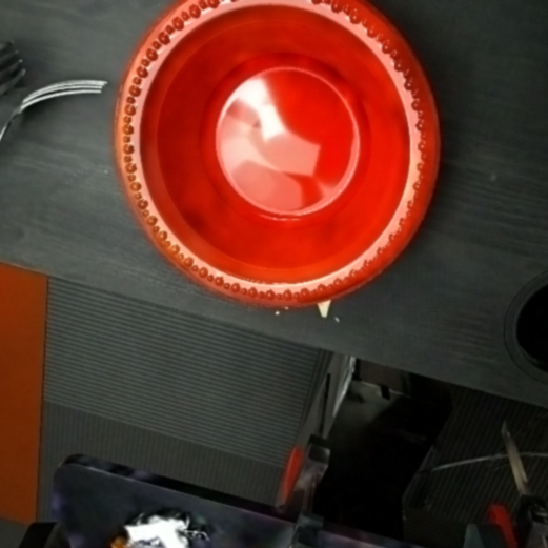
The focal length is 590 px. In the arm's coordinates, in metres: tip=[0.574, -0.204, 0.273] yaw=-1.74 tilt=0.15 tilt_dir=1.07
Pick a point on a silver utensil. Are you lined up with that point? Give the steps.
Silver utensil: at (25, 103)
Going straight down, the gripper lands at: (343, 234)
Error right in the picture ≈ -0.193 m
Error up in the picture ≈ 0.073 m
Picture right, in the arm's axes = (cos(yaw), sin(yaw)) = (cos(-1.74), sin(-1.74)) = (-0.168, -0.986)
Picture up, in the arm's axes = (-sin(yaw), cos(yaw)) = (0.986, -0.168)
Move = error right · picture right + error up · picture up = -0.193 · (-0.168, -0.986) + 0.073 · (0.986, -0.168) = (0.104, 0.178) m
New position = tip + move = (0.574, -0.204) + (0.104, 0.178) = (0.678, -0.026) m
Distance to move = √(0.104² + 0.178²) = 0.206 m
Lined up (within 0.02 m)? 0.206 ≥ 0.02, so no
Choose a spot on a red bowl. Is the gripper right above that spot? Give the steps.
Red bowl: at (313, 143)
Going straight down, the gripper lands at: (343, 234)
Error right in the picture ≈ -0.022 m
Error up in the picture ≈ 0.049 m
Picture right, in the arm's axes = (cos(yaw), sin(yaw)) = (cos(-1.74), sin(-1.74)) = (-0.168, -0.986)
Picture up, in the arm's axes = (-sin(yaw), cos(yaw)) = (0.986, -0.168)
Move = error right · picture right + error up · picture up = -0.022 · (-0.168, -0.986) + 0.049 · (0.986, -0.168) = (0.052, 0.013) m
New position = tip + move = (0.574, -0.204) + (0.052, 0.013) = (0.626, -0.191) m
Distance to move = √(0.052² + 0.013²) = 0.054 m
Lined up (within 0.02 m)? 0.054 ≥ 0.02, so no
